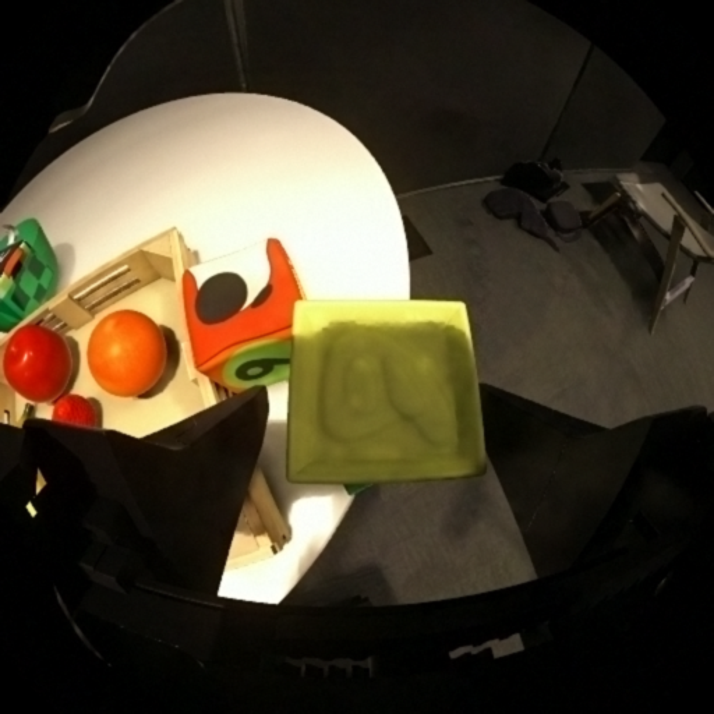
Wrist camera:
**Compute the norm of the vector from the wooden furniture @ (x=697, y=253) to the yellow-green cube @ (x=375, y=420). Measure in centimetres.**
176.2

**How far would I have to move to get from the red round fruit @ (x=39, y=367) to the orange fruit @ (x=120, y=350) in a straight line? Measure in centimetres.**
11.9

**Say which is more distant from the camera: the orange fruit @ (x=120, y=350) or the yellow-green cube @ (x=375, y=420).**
orange fruit

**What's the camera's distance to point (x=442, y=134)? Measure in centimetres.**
107.0

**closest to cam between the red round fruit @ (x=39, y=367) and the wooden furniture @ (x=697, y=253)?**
red round fruit

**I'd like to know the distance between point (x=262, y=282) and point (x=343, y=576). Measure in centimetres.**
92.9

